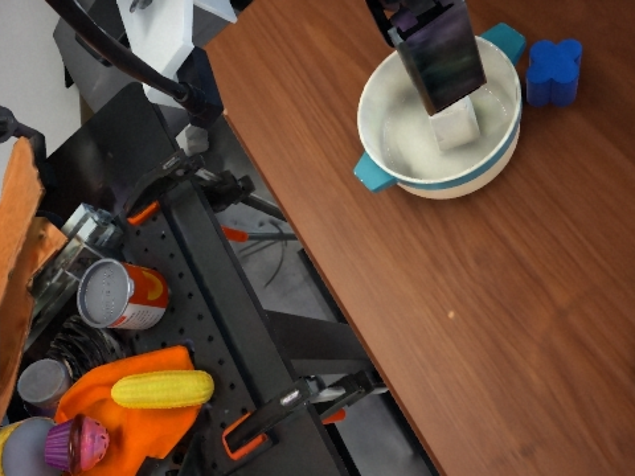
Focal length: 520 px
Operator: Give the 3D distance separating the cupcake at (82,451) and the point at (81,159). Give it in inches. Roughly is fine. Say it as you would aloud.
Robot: Fourteen inches
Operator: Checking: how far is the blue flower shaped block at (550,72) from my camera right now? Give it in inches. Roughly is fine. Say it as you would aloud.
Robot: Fifteen inches
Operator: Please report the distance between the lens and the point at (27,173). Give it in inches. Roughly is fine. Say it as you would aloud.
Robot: Twenty-three inches
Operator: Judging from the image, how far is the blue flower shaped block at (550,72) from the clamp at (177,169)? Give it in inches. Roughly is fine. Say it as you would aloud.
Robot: Fourteen inches
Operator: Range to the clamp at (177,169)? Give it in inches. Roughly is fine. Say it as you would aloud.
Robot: Twenty inches
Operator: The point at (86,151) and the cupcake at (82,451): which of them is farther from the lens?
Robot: The point at (86,151)
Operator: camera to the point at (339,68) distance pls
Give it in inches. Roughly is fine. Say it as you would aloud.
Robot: Twenty inches
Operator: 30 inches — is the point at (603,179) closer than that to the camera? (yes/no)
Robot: Yes
